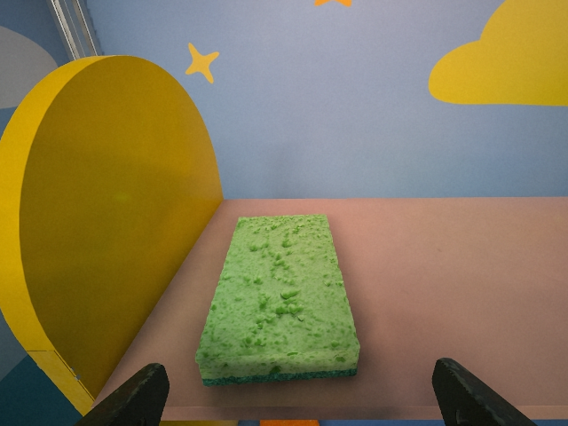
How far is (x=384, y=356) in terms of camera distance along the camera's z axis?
4.91 inches

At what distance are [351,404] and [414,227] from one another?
0.156 m

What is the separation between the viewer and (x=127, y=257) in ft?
0.466

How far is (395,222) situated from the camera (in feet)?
0.751

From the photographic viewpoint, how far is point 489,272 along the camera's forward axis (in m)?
0.168

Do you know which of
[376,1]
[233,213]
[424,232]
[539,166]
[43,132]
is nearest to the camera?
[43,132]

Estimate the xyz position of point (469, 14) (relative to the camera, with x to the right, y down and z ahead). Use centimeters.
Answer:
(21.1, -22.4, 27.9)

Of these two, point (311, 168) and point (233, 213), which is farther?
point (311, 168)

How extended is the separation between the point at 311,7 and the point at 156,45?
228 millimetres

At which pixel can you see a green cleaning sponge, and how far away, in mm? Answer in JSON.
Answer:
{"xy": [306, 310], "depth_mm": 128}

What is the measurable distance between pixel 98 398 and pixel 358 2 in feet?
1.350

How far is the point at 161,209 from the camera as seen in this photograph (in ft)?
0.565

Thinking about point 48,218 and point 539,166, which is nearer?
point 48,218

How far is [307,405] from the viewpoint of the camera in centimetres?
11.0

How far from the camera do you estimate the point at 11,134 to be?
9.9 centimetres

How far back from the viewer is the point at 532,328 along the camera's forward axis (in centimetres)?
13.0

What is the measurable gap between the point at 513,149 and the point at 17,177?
46.9 cm

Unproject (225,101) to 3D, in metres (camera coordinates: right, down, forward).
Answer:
(-0.084, -0.167, 0.405)
